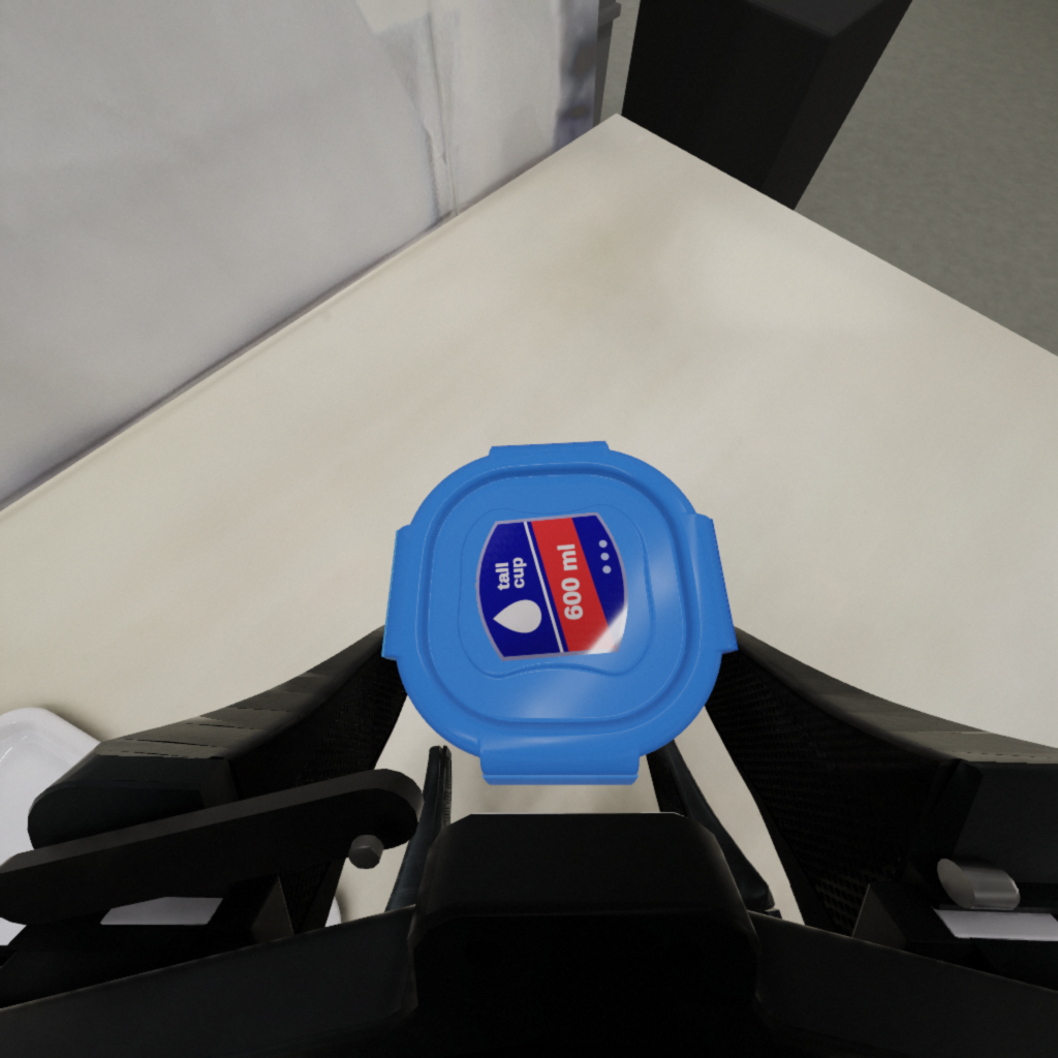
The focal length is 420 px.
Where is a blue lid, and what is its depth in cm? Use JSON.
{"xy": [566, 677], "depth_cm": 9.8}
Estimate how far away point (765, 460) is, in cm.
33.1
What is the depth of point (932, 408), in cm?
34.9
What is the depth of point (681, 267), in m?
0.40
